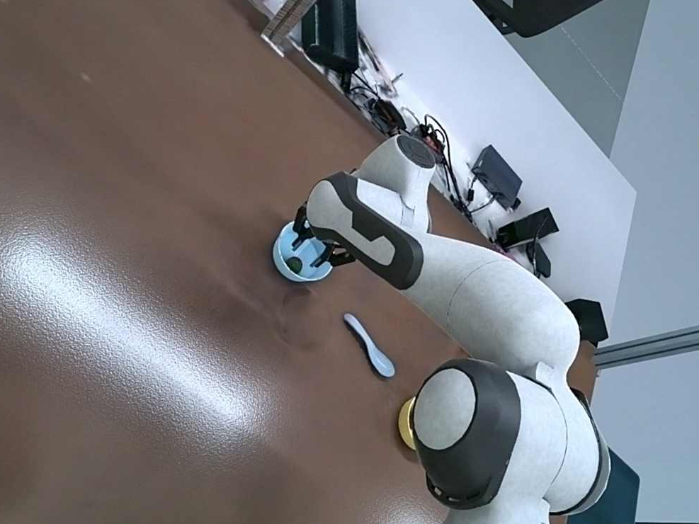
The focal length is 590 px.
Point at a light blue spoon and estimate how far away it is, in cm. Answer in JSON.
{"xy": [372, 351], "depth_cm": 116.9}
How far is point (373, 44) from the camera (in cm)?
152.8
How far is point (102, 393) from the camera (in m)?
0.86
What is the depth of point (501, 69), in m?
1.88
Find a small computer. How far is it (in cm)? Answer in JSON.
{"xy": [489, 171], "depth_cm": 159.2}
